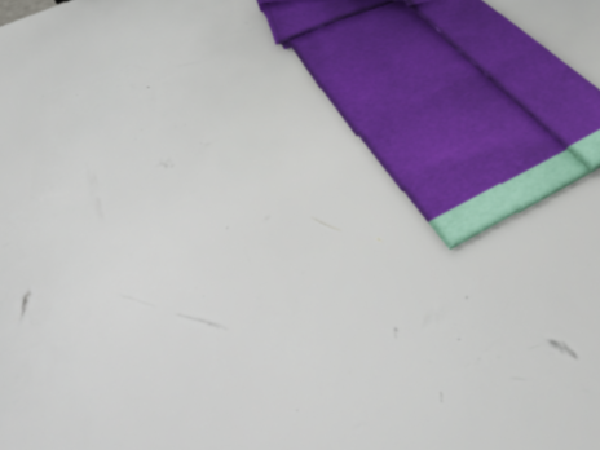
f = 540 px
Estimate the distance that separates pixel column 300, row 194 and the sweatshirt at column 454, row 113. I need it in centimetres.
I'd say 16.5 centimeters.

distance from pixel column 278, row 431 to pixel column 374, row 281? I need it in centimetres.
Roughly 12.0 centimeters in a straight line.

How far does the sweatshirt at column 454, row 113 lie from the point of view of this shot? I need it in centimetres.
It's 48.6 centimeters away.

